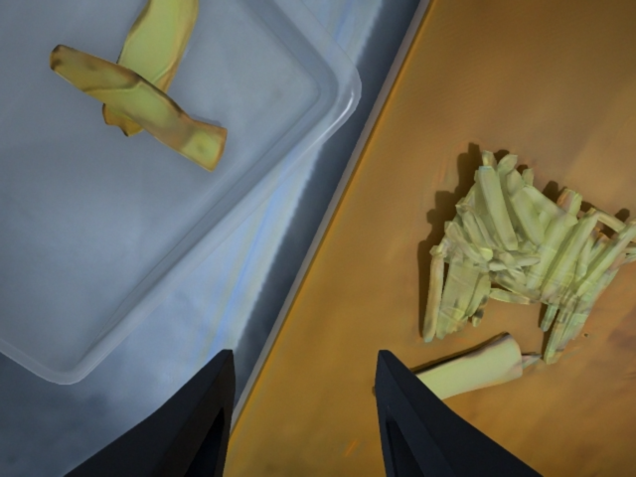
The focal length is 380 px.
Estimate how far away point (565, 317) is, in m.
0.187
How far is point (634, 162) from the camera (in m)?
0.165
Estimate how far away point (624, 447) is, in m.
0.227
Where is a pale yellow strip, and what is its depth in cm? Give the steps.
Position in the image: (501, 228)
Opposite edges: (484, 165), (509, 250)
Size in the image = sqrt((509 - 484)^2 + (250 - 165)^2) = 89 px
Physical size: about 3.8 cm
Depth = focal length * physical size / size in the image = 380 * 3.8 / 89 = 16.2 cm
